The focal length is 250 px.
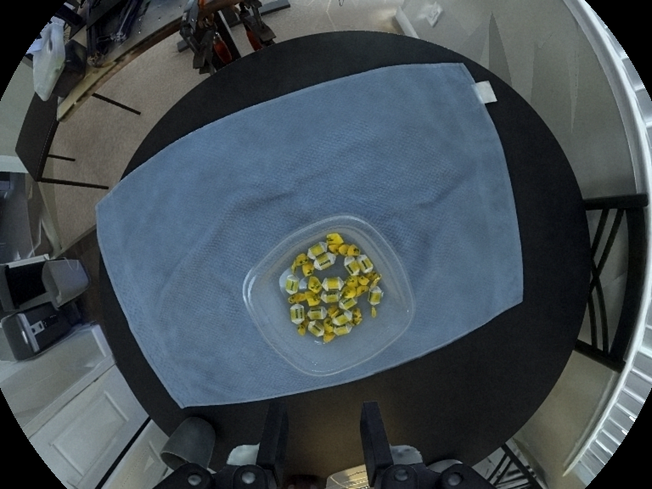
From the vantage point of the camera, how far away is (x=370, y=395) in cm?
33.7

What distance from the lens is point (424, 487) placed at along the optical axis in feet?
0.157

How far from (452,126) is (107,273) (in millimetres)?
597

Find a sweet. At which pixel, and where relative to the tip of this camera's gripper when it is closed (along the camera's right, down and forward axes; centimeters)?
[348, 292], offset (2.8, -2.2, 19.8)

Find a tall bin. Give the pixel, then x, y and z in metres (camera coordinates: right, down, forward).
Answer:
(70,321), at (-1.715, 0.516, 0.945)

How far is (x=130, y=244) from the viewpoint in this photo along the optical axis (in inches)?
11.27

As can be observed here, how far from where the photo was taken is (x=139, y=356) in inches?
12.87

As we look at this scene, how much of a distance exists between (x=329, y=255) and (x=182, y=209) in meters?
0.208

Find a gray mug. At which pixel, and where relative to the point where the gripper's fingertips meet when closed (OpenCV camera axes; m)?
[189, 449], offset (-0.227, 0.262, 0.165)

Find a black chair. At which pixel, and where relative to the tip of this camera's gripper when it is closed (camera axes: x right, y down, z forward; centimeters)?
(596, 200), offset (61.0, -17.9, 20.4)

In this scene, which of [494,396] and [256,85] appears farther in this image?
[494,396]

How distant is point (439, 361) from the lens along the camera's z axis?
332 millimetres

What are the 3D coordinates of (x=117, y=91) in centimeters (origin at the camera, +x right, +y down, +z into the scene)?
(-131.9, -97.0, 93.1)

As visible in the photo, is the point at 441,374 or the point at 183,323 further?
the point at 441,374

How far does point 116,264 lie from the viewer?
11.68 inches

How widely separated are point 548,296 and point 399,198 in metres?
0.372

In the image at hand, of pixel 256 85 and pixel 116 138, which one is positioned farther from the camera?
pixel 116 138

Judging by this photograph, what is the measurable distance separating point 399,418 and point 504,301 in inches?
10.70

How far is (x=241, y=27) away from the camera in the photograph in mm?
907

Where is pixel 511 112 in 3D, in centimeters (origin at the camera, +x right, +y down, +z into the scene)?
(30.6, -21.8, 28.2)

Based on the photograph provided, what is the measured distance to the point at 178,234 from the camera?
0.968 ft
